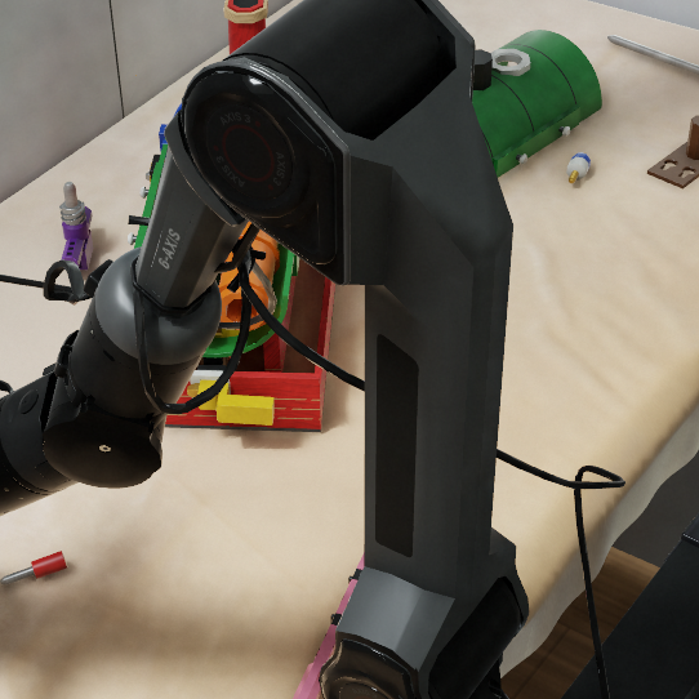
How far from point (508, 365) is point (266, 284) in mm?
447

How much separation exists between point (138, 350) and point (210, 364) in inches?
17.20

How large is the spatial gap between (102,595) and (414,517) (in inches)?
16.04

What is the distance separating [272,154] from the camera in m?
0.550

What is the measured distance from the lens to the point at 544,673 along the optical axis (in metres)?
1.904

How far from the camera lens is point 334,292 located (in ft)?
4.118

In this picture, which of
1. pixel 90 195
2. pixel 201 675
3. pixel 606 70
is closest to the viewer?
pixel 201 675

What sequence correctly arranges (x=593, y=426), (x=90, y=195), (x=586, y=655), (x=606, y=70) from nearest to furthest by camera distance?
1. (x=593, y=426)
2. (x=90, y=195)
3. (x=606, y=70)
4. (x=586, y=655)

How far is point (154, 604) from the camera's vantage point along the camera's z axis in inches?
39.61

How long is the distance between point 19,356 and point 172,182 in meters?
0.609

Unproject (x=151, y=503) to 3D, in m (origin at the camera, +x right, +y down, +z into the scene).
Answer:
(-0.136, 0.106, 1.077)

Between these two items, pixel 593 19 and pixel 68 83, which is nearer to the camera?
pixel 68 83

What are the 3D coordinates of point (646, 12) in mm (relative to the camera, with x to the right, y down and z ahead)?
(291, -331, 1608)

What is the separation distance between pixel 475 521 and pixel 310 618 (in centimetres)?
34.8

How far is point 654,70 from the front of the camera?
152.0 centimetres

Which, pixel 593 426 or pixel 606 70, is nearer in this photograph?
pixel 593 426

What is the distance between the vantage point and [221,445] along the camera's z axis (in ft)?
3.683

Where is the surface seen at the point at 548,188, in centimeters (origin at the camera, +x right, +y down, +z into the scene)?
(16.8, -13.6, 137.0)

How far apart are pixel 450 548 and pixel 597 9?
105.7 centimetres

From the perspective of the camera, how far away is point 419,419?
24.63 inches

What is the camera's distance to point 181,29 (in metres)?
1.514

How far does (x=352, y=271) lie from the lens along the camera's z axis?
570 millimetres

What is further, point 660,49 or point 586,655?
point 586,655
